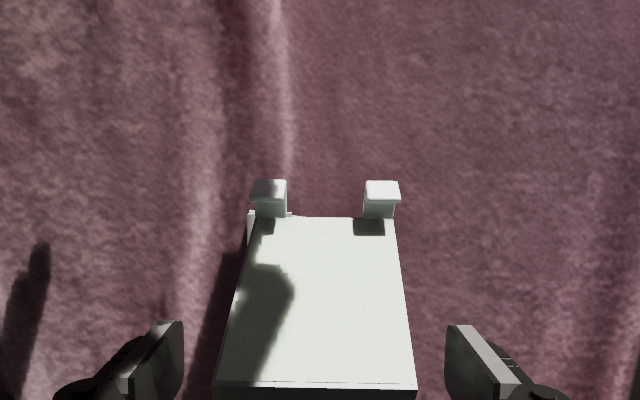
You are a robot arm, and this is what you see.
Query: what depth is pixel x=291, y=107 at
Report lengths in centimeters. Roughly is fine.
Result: 21 cm
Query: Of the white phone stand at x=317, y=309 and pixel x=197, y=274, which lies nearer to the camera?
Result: the white phone stand at x=317, y=309
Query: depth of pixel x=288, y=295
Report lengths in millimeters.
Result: 155 mm
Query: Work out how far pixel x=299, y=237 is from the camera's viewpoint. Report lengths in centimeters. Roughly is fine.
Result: 18 cm
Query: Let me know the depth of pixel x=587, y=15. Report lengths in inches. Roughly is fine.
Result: 8 in
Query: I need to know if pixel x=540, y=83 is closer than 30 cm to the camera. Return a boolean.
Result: true
